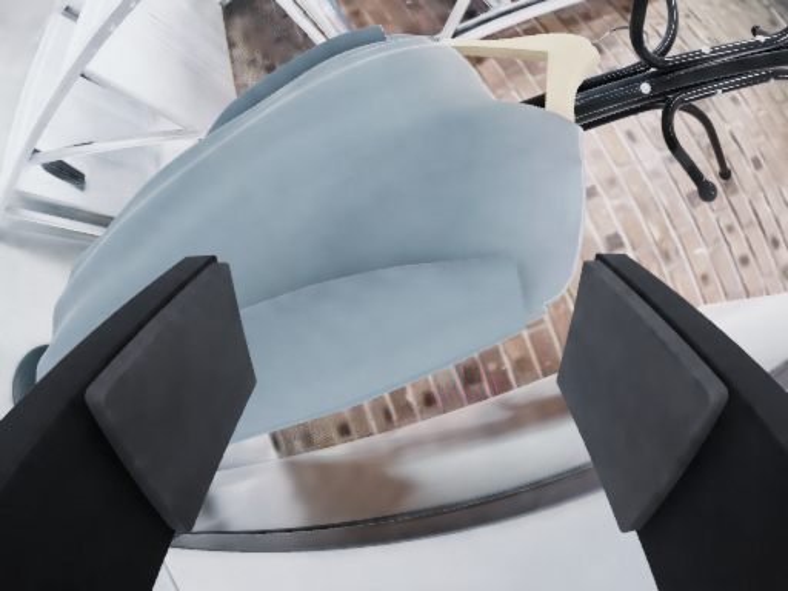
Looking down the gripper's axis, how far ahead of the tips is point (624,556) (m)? approximately 0.023 m
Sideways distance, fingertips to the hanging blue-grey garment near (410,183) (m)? 0.003 m to the right
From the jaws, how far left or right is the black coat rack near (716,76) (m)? 0.302 m to the right
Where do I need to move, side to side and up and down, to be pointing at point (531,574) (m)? 0.085 m to the right / 0.209 m down
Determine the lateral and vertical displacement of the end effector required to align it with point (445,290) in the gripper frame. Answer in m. 0.017 m to the right / 0.033 m down
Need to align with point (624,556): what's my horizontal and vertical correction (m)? 0.141 m to the right / 0.186 m down
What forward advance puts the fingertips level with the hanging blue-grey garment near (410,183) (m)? approximately 0.155 m
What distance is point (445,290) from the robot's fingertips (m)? approximately 0.091 m
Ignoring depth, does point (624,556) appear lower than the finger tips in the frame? yes
